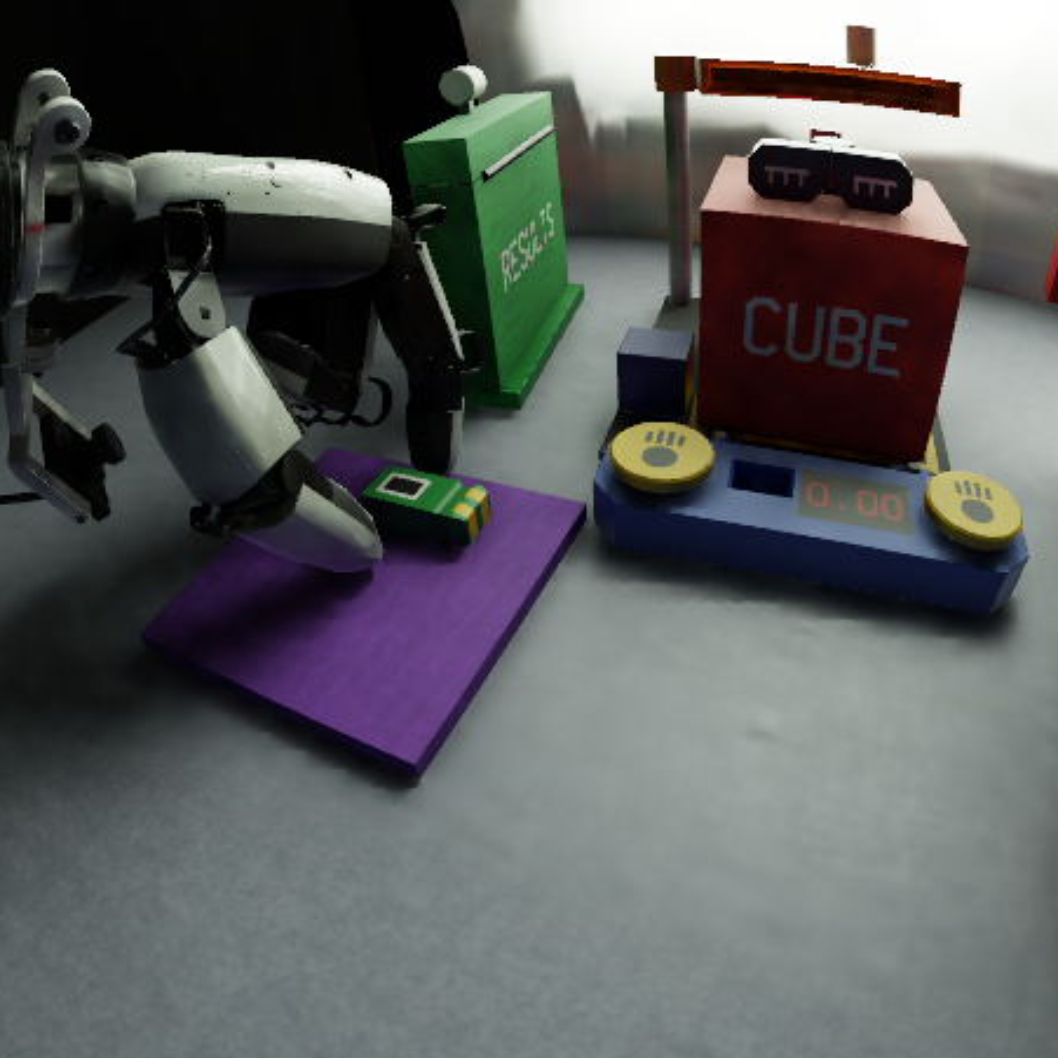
shallower of the timer and the blue block near <646, 360>: the timer
the green block near <449, 514> len: 5 centimetres
range to the purple square slab: 23 centimetres
